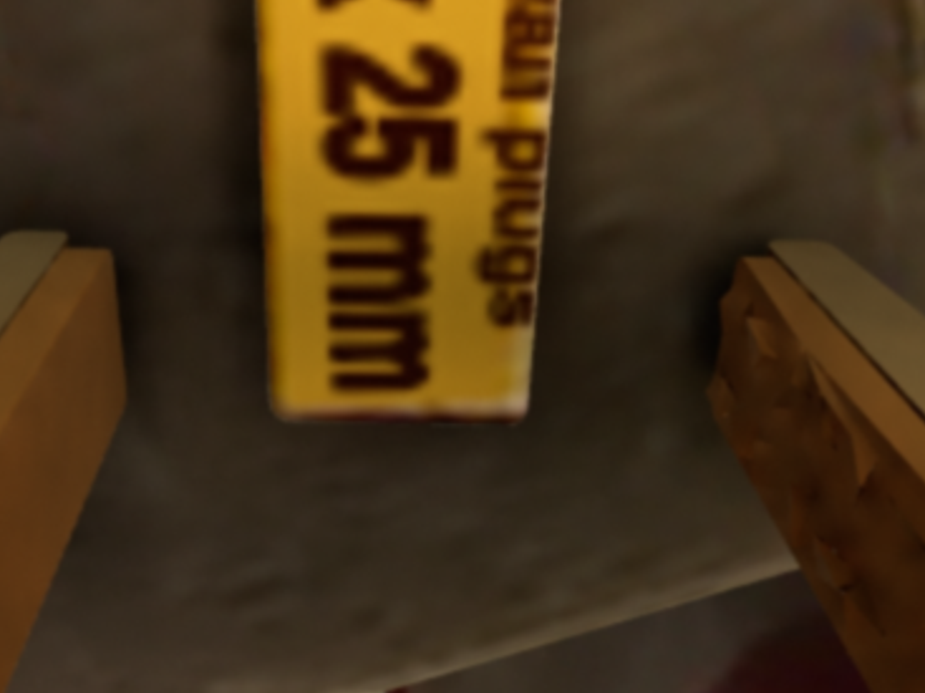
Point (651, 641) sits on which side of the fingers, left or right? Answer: right
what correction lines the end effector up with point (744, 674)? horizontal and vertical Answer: 0.057 meters to the right / 0.092 meters down
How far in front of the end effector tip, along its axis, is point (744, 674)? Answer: roughly 0.057 meters
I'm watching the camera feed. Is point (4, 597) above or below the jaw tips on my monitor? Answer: below
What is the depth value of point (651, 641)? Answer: roughly 0.186 meters
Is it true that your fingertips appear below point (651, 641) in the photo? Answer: no
